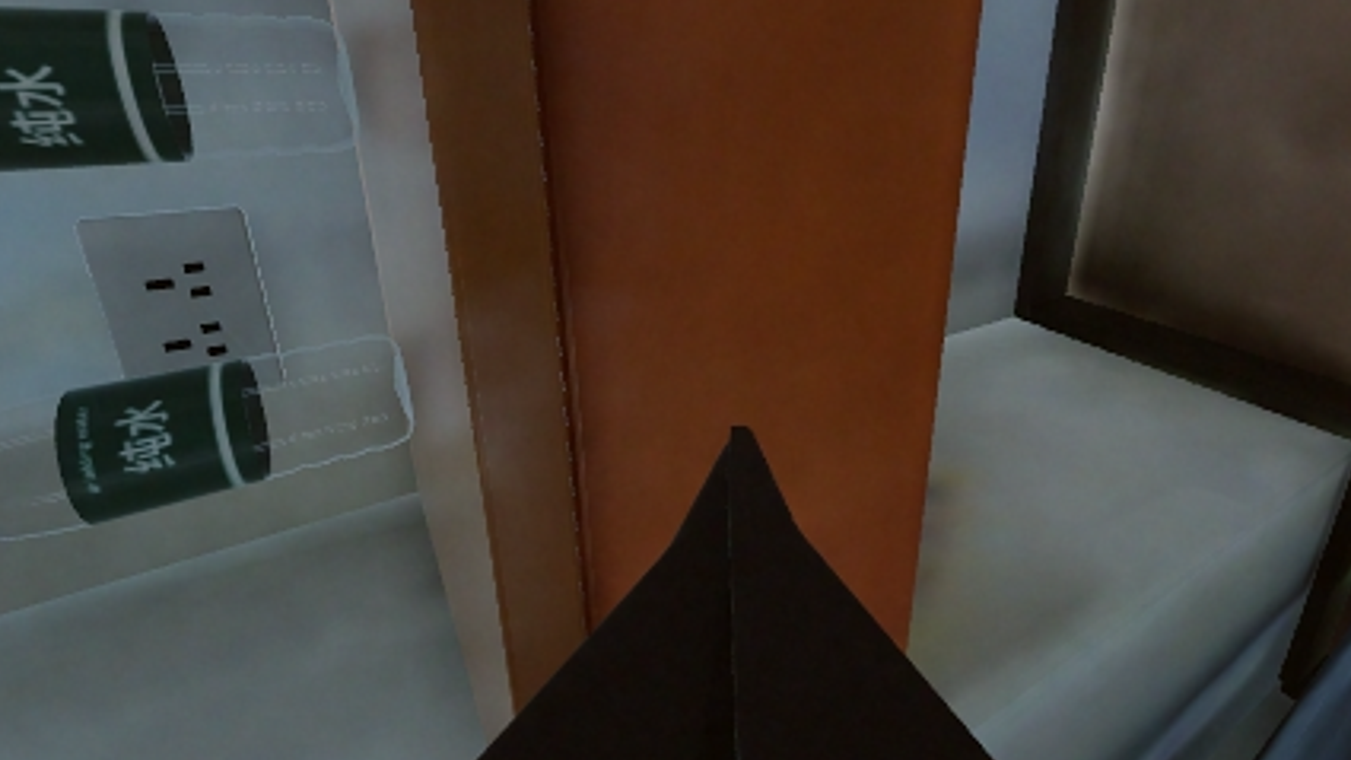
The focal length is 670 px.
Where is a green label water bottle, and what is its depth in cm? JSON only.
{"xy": [116, 87], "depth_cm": 25.9}
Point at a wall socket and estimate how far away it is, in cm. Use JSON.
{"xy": [112, 240], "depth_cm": 36.5}
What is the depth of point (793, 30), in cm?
18.0
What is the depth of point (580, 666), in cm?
5.6
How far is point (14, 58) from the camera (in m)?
0.244
